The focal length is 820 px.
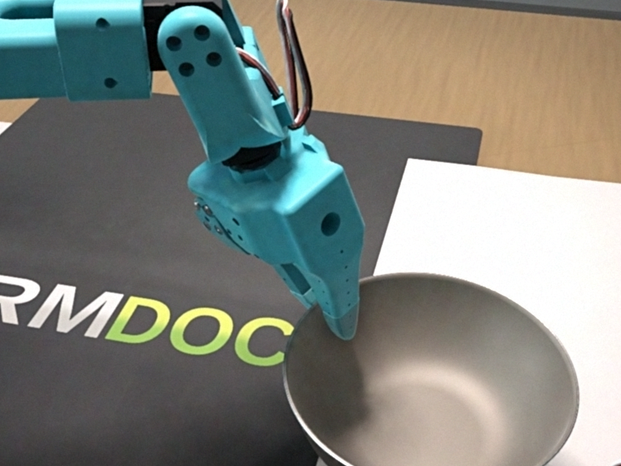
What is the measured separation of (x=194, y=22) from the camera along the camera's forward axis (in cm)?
26.6

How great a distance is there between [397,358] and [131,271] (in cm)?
21.3

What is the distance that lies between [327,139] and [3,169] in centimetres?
25.5

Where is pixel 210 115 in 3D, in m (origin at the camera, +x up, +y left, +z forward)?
(0.041, 0.035, 0.286)

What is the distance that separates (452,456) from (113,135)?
0.427 m

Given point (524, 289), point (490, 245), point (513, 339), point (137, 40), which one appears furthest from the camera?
point (490, 245)

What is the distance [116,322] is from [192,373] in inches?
2.60

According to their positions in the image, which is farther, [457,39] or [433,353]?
[457,39]

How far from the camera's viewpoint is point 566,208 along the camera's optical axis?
585mm

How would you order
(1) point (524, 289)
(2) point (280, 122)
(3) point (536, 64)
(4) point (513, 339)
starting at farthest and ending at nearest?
(3) point (536, 64) > (1) point (524, 289) > (4) point (513, 339) > (2) point (280, 122)

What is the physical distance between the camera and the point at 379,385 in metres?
0.390

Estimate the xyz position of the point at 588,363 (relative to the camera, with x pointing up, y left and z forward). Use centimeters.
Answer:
(-7.4, -15.7, 46.7)

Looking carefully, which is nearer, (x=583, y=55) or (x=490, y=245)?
(x=490, y=245)

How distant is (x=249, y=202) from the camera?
0.316 meters

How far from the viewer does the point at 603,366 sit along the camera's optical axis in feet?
1.524

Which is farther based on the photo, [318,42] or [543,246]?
[318,42]

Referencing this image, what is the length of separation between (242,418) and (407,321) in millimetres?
107

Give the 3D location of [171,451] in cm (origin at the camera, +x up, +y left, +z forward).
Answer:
(-11.2, 7.1, 42.1)

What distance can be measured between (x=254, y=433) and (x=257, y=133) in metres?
0.195

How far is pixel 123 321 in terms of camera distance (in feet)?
1.636

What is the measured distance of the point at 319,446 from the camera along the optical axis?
317mm

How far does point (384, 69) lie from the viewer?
0.767 metres

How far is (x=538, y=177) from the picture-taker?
0.616 metres
